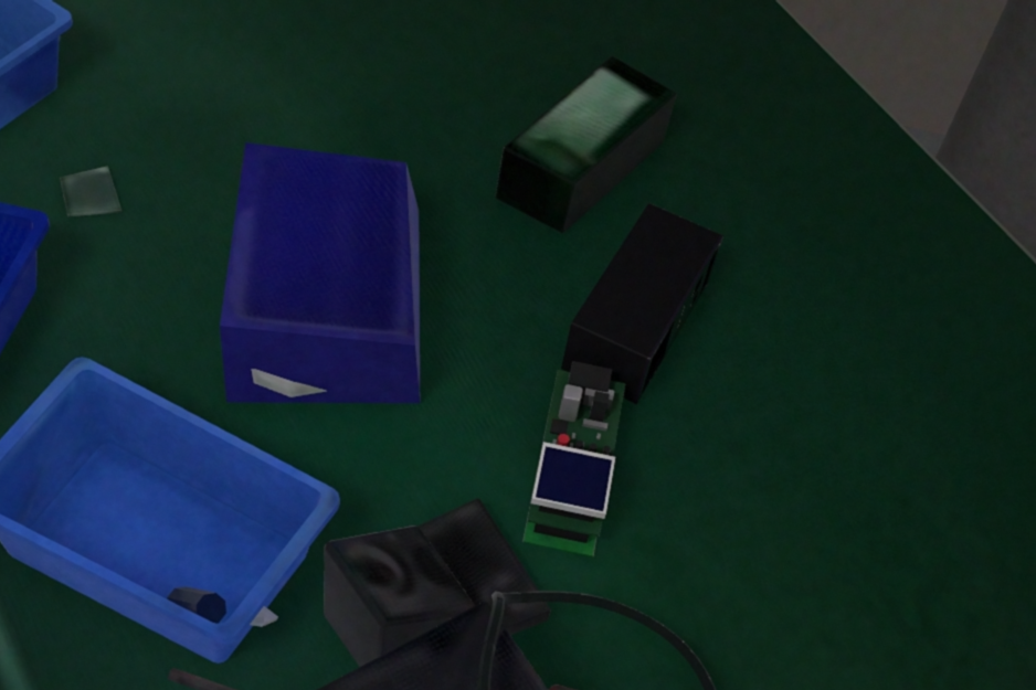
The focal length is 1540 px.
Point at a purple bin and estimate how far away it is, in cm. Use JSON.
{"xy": [324, 342], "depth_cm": 73.1}
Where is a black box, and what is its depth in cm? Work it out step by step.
Location: (610, 116)
Endpoints: (513, 208), (654, 80)
Apparent span = √((654 − 513)² + (208 − 80)²) = 190 px
Physical span ≈ 11.0 cm
Distance = focal length × physical span ÷ apparent span = 1540 × 11.0 ÷ 190 = 89.2 cm
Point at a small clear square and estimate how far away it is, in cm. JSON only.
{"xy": [75, 189], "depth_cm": 84.5}
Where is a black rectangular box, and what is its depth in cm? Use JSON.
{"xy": [625, 314], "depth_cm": 77.2}
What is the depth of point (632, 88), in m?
0.866
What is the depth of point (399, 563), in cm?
66.9
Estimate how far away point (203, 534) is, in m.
0.725
